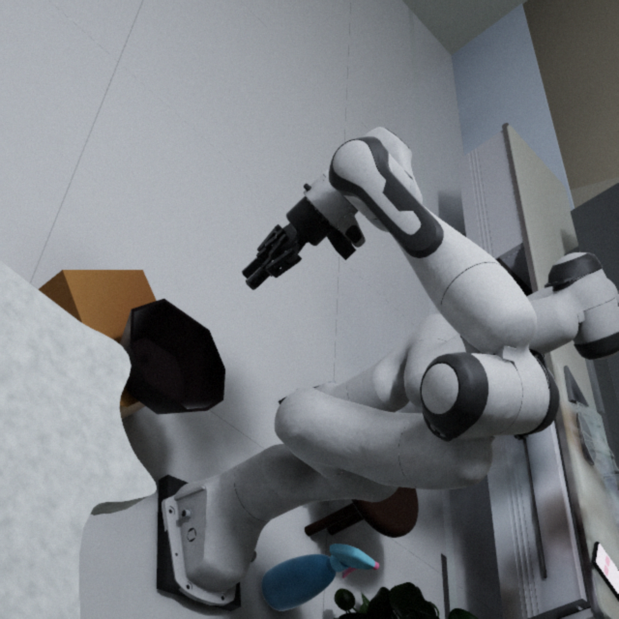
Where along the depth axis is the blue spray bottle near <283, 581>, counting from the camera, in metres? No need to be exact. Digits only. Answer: 1.7
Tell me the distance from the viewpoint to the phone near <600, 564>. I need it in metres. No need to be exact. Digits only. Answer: 2.0
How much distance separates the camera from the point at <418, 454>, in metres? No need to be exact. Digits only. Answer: 1.3
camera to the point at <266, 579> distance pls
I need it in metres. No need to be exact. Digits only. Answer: 1.8
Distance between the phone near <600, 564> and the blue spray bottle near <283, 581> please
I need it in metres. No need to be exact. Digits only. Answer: 0.7
